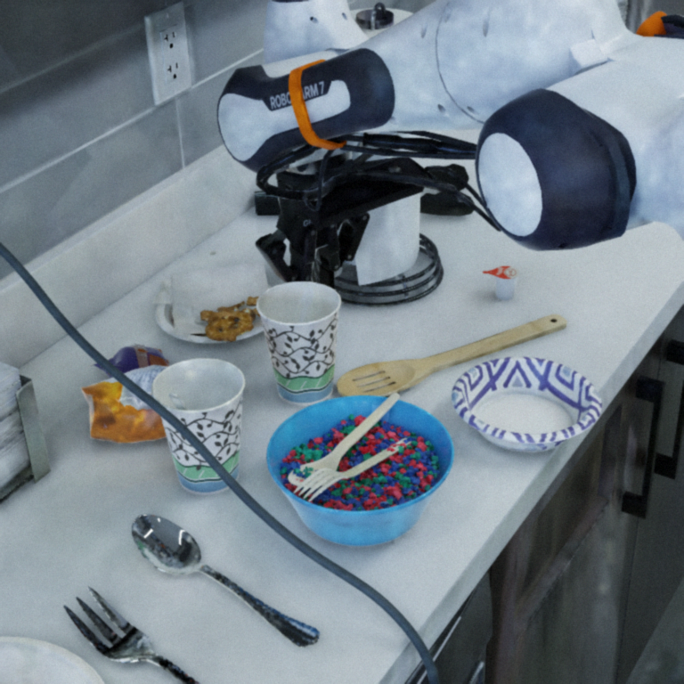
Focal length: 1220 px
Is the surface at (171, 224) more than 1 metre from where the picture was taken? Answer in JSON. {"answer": true}
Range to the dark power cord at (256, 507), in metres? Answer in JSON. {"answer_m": 1.06}
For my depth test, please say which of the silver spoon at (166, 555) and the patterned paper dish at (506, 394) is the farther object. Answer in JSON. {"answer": "patterned paper dish"}
